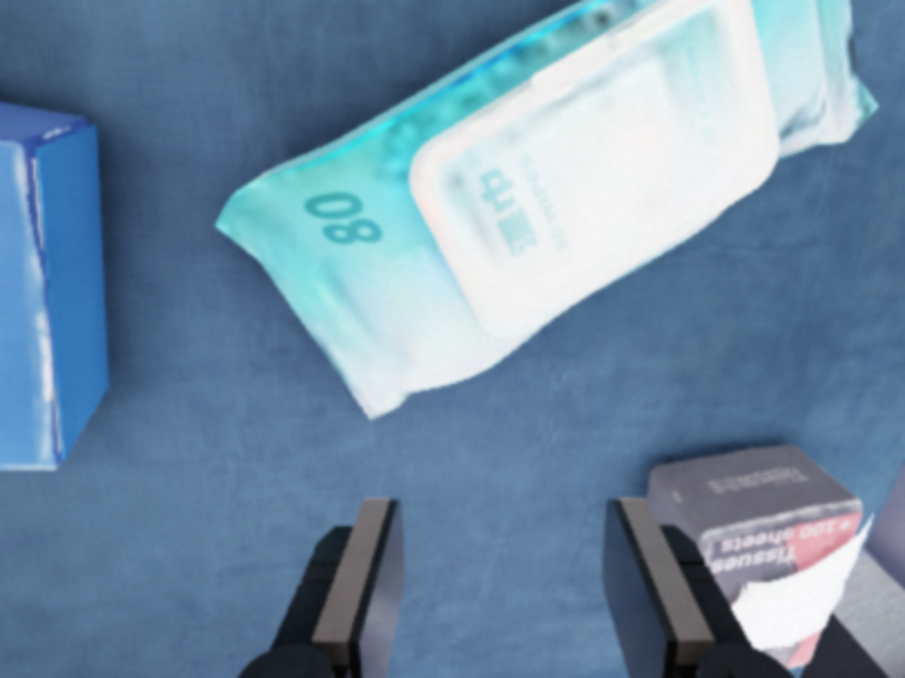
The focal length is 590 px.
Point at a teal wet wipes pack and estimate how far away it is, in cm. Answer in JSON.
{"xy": [707, 23], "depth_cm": 15.5}
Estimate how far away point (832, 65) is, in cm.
19.5
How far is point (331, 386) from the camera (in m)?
0.236
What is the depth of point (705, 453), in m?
0.305
